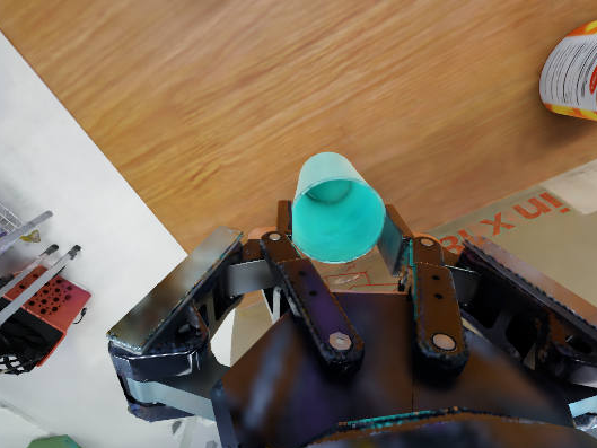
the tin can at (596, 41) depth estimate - 21 cm
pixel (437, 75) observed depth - 25 cm
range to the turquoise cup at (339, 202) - 22 cm
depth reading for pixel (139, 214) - 113 cm
